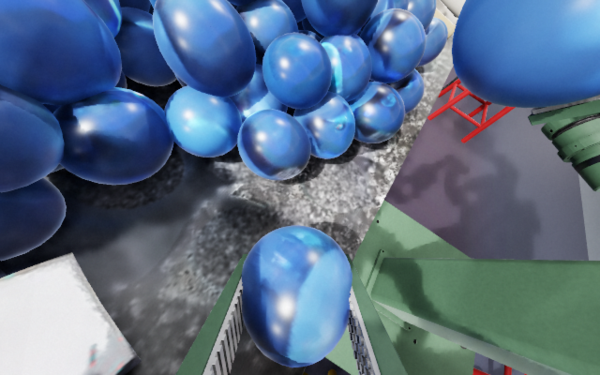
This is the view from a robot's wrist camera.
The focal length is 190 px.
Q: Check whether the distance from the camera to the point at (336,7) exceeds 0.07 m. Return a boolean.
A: True
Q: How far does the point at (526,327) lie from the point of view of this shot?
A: Roughly 0.26 m
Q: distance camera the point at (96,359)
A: Roughly 0.11 m
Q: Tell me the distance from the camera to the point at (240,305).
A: Roughly 0.10 m
